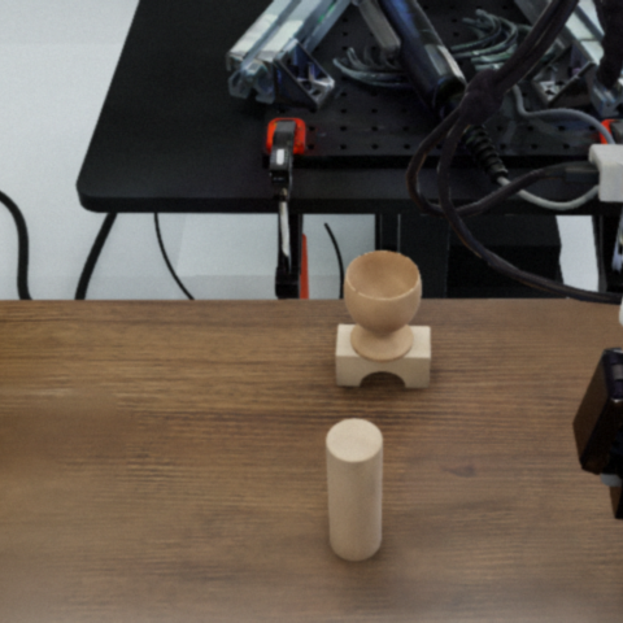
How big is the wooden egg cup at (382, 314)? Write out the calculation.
Real size ≈ 7.1 cm
Endpoints: (382, 250), (382, 363)
Size in pixels = 363 - 250 = 113 px
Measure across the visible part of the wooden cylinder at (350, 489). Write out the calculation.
Real size ≈ 2.8 cm
Endpoints: (328, 489), (381, 489)
Size in pixels = 381 - 328 = 53 px
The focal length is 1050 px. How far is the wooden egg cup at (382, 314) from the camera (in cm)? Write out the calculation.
Distance from the camera = focal length × real size / size in pixels = 1050 × 7.1 / 113 = 66.0 cm
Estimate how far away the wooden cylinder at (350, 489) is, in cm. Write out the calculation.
Distance from the camera = focal length × real size / size in pixels = 1050 × 2.8 / 53 = 55.5 cm
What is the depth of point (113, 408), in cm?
67.4
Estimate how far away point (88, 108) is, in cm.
219.7
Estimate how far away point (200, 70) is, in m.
0.933
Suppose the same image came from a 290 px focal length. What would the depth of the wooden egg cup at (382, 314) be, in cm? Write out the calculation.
Distance from the camera = focal length × real size / size in pixels = 290 × 7.1 / 113 = 18.2 cm
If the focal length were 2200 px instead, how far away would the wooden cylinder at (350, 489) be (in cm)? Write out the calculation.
Distance from the camera = focal length × real size / size in pixels = 2200 × 2.8 / 53 = 116.2 cm
